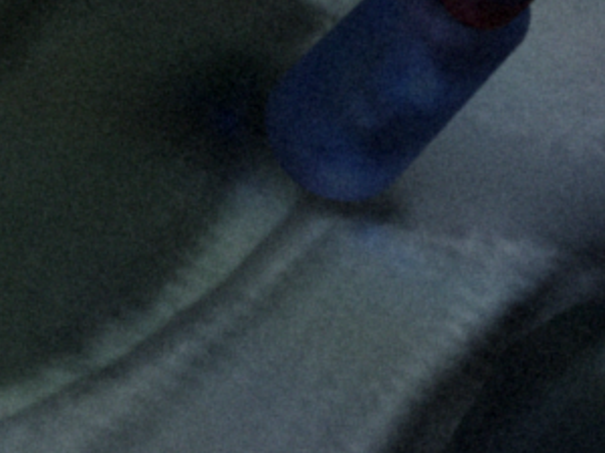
- Can you estimate how far point x=275, y=23 is from the blue thread cone @ x=390, y=45?
[A] 3.0 cm [B] 4.4 cm [C] 6.6 cm [D] 9.8 cm
- D
- What is the depth value of point x=283, y=147?
[A] 23.9 cm [B] 42.7 cm
- B
- How distant is point x=206, y=260 from point x=184, y=77?
[A] 6.4 cm [B] 3.9 cm
- A
